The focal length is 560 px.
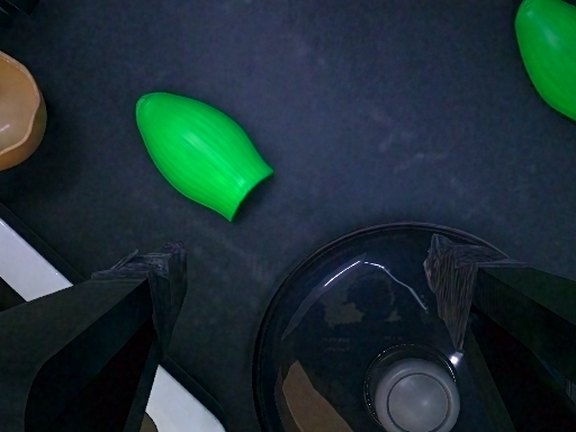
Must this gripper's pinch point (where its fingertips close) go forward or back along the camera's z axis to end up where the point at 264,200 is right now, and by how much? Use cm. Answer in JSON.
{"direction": "forward", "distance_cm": 6.5}

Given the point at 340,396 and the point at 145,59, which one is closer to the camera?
the point at 340,396

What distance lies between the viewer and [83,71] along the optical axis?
0.721 ft

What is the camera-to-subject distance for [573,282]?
107mm

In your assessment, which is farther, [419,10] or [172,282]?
[419,10]

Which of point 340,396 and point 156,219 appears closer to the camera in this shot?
point 340,396

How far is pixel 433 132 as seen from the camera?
0.694 ft

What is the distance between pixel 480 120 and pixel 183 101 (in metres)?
0.113

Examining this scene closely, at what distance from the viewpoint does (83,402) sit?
0.371 feet

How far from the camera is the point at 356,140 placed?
21.3 cm

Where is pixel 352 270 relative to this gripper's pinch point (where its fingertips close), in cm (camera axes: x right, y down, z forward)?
(1.8, 1.1, 5.0)

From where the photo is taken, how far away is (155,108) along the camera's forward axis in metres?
0.212

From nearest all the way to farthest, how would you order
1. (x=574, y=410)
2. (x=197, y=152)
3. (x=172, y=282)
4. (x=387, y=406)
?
(x=574, y=410)
(x=172, y=282)
(x=387, y=406)
(x=197, y=152)

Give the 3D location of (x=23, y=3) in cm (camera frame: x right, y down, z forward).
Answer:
(-10.1, -8.1, 21.3)

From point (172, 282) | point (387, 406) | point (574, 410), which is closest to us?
point (574, 410)

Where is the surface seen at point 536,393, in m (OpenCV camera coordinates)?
(0.051, 0.036, 0.113)

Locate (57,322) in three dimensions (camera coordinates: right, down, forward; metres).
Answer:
(-0.038, 0.017, 0.091)

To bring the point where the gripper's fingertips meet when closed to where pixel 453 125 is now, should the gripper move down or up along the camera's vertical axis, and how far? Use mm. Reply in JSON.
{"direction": "up", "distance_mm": 43}

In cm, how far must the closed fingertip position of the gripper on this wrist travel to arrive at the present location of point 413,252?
6.3

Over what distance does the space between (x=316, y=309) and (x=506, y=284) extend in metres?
0.100

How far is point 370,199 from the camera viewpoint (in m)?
0.213

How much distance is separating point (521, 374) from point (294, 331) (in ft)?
0.317

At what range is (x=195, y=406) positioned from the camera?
7.14 inches

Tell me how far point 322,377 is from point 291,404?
0.015 metres

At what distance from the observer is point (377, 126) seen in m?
0.213

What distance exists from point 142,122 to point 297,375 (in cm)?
11.2

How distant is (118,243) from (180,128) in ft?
0.171
